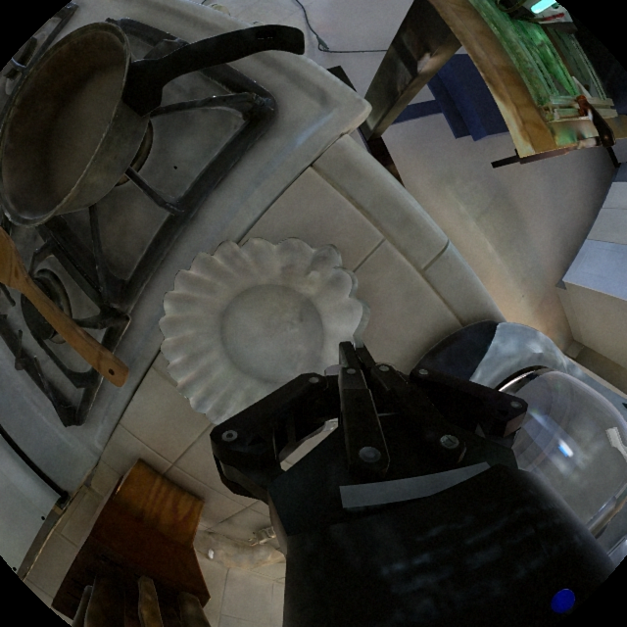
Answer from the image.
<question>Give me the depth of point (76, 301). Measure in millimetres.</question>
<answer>~244 millimetres</answer>
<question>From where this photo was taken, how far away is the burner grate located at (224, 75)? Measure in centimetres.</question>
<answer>~15.2 centimetres</answer>
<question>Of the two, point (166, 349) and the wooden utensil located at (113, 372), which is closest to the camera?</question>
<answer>Point (166, 349)</answer>
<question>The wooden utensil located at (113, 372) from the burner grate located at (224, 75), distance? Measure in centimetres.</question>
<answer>~27.7 centimetres</answer>
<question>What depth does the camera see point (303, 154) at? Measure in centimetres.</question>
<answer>~18.0 centimetres</answer>
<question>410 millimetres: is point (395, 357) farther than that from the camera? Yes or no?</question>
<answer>No</answer>
